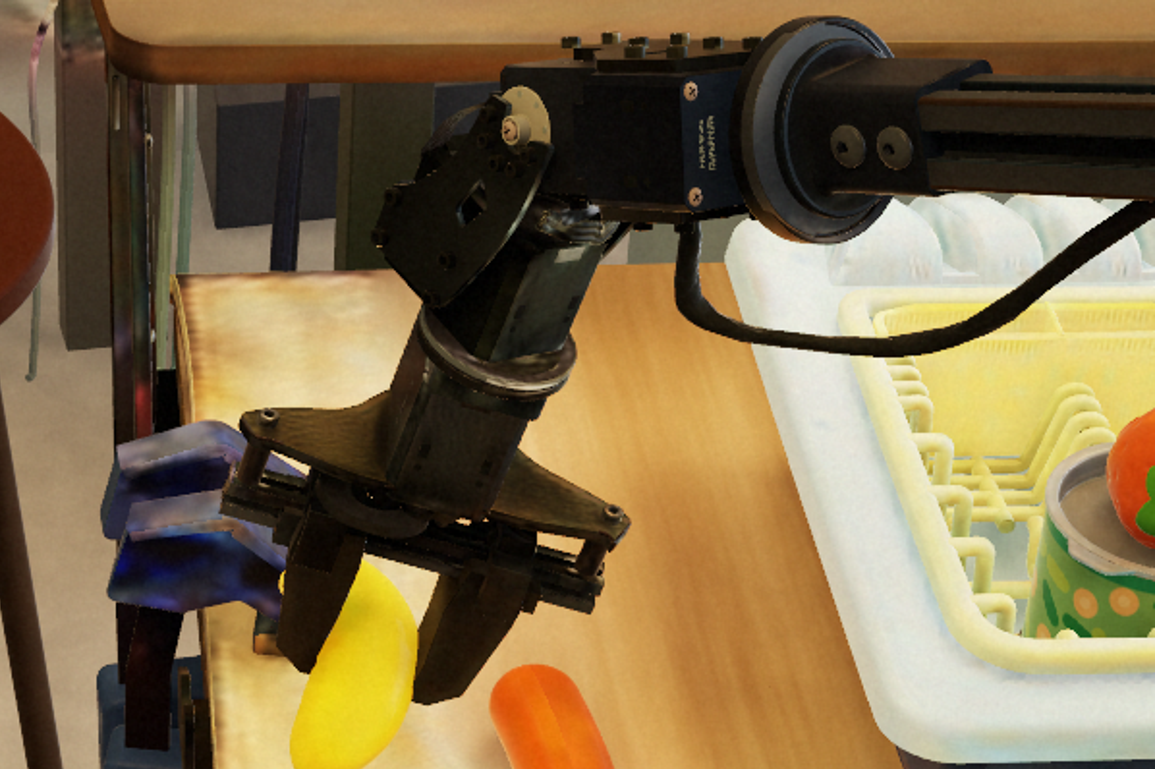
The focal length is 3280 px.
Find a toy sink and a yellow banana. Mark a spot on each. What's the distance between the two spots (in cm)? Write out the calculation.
Toy sink: pixel (984, 764), depth ≈ 86.6 cm
Yellow banana: pixel (340, 725), depth ≈ 83.0 cm
Difference across the image ≈ 16.9 cm
Depth difference = 86.6 - 83.0 = 3.6 cm
Distance = √(difference across the image² + depth difference²) = √(16.9² + 3.6²) = 17.3 cm
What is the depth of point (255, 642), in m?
0.973
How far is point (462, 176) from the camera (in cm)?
76.2
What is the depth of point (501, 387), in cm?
78.2
